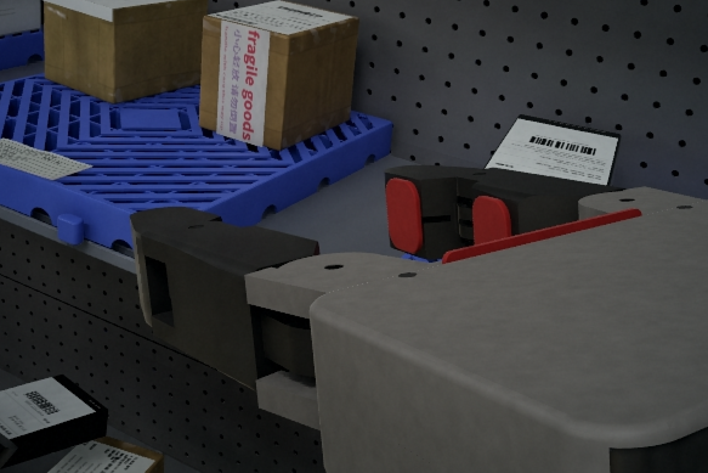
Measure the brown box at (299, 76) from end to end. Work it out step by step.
Real size ≈ 13.2 cm
Endpoints: (201, 67), (353, 82)
Size in pixels = √((353 − 201)² + (82 − 67)²) = 153 px
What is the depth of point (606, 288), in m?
0.23
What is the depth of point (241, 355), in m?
0.30
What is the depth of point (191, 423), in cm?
110.6
